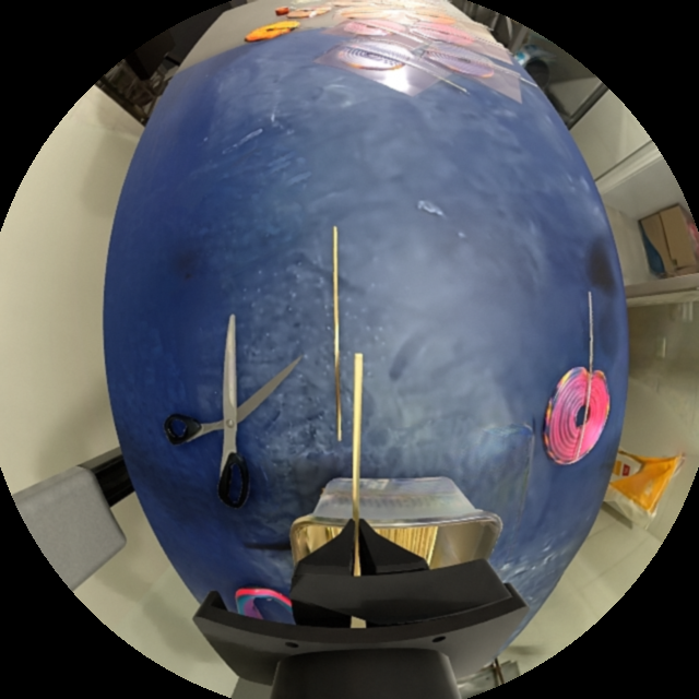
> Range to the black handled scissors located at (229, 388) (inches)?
approximately 10.5in
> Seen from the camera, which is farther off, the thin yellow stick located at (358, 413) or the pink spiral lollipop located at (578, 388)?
the pink spiral lollipop
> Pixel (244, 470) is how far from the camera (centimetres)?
approximately 26.5cm
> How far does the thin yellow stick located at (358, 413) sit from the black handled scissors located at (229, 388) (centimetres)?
approximately 20.2cm
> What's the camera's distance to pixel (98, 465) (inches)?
approximately 12.7in
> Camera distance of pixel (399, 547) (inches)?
approximately 3.2in
